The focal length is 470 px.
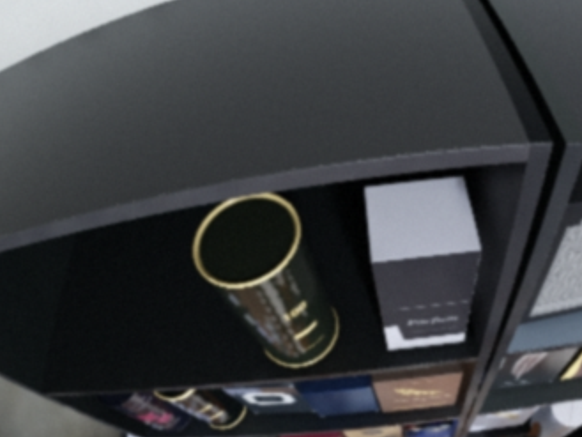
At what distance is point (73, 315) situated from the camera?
58.6 centimetres

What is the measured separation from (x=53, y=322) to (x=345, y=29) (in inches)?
21.17

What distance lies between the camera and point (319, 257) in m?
0.539

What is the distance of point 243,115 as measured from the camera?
0.258m

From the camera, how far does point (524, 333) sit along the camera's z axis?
0.422 m

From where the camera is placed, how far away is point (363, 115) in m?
0.235

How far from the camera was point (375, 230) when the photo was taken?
0.334 m

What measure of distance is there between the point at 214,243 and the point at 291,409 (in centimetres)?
43.0

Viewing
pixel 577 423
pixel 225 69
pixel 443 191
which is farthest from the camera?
pixel 577 423

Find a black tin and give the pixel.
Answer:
[291,305]

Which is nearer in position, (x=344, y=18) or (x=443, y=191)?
(x=344, y=18)

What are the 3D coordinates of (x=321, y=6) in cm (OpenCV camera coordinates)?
(1.7, -15.6, 32.1)

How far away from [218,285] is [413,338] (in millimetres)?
201

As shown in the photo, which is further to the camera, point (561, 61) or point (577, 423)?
point (577, 423)

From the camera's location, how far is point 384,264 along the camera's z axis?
1.054ft

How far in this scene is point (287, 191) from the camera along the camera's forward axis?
2.012 ft

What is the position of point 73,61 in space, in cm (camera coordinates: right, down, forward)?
(-19.9, -14.7, 38.3)
